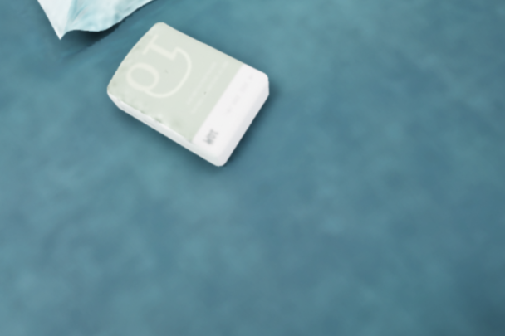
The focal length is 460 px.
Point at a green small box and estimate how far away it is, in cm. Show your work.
Position in the image: (166, 80)
Opposite edges: (128, 53), (249, 125)
Apparent size = √((249 - 128)² + (125 - 53)²) = 141 px
Physical size ≈ 7.5 cm
Depth = focal length × physical size / apparent size = 460 × 7.5 / 141 = 24.5 cm
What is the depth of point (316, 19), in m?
0.266
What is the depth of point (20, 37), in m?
0.287
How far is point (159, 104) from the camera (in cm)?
23.2
